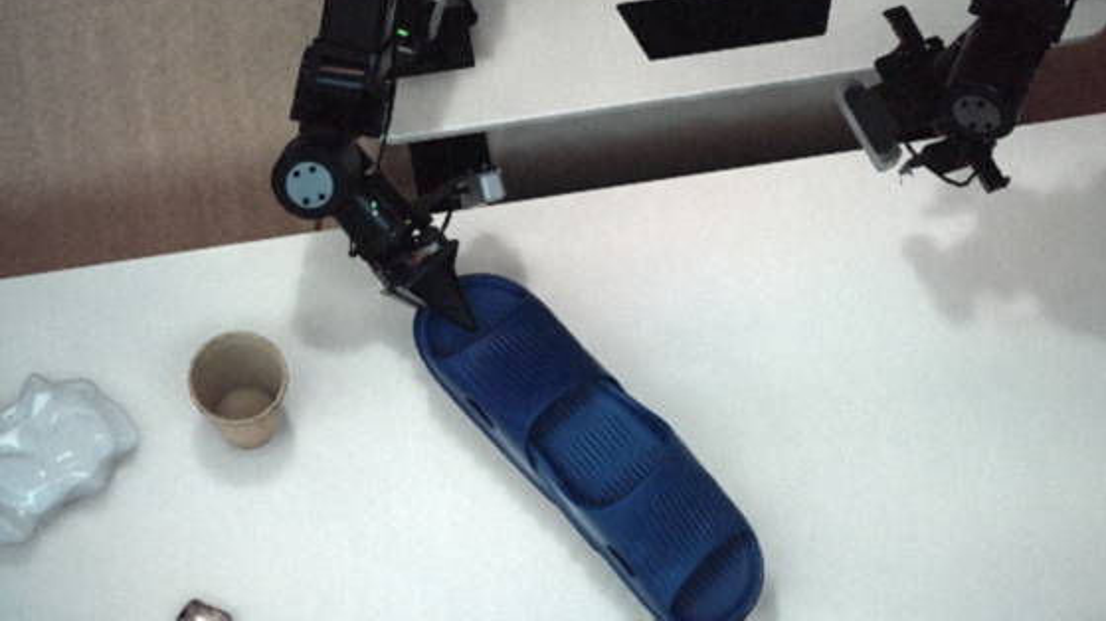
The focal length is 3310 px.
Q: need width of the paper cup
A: Approximately 0.08 m
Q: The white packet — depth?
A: Approximately 2.76 m
